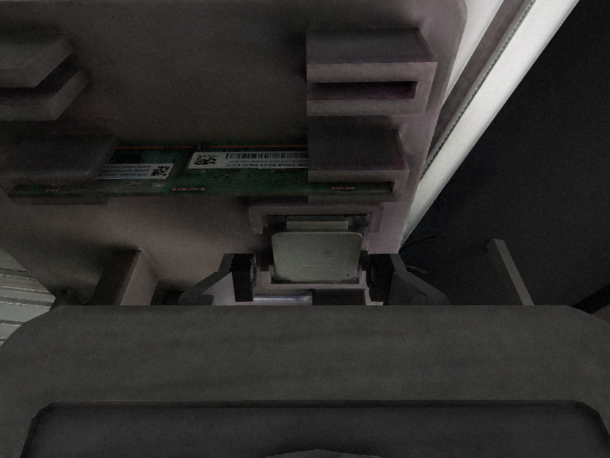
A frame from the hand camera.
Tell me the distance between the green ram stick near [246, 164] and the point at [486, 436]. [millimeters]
110 mm
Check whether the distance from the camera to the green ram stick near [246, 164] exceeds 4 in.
Yes
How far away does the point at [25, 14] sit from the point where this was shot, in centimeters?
10.6 cm
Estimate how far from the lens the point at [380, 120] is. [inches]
5.2 in
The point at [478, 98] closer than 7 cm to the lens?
No
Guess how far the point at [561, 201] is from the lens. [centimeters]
132.7 cm
